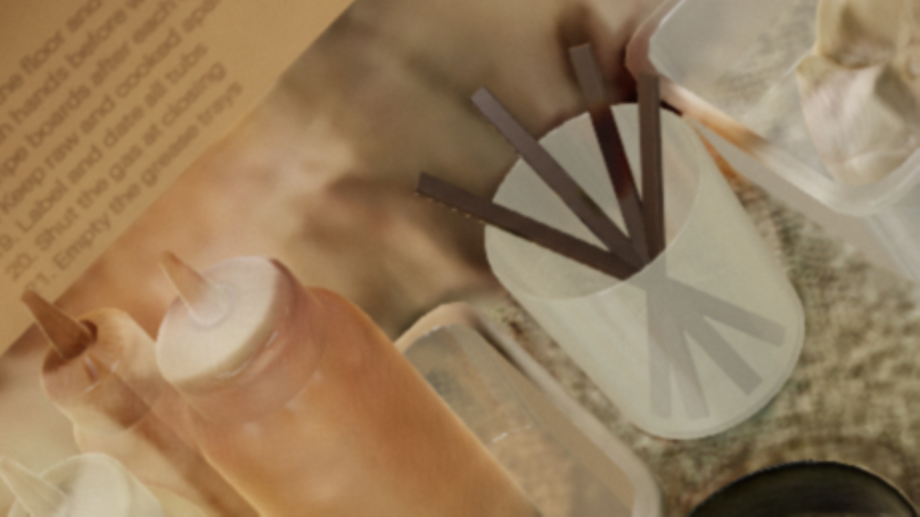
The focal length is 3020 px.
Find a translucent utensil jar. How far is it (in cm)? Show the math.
Location: (704, 331)
Opposite edges: (568, 355), (755, 228)
Size in pixels = √((755 - 568)² + (355 - 228)²) = 226 px
Real size ≈ 8.0 cm
Distance = focal length · real size / size in pixels = 3020 · 8.0 / 226 = 106.9 cm
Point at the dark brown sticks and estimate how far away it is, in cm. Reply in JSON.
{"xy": [638, 227], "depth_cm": 108.6}
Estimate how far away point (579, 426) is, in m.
1.05
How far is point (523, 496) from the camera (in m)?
1.02
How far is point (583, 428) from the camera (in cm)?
104.4
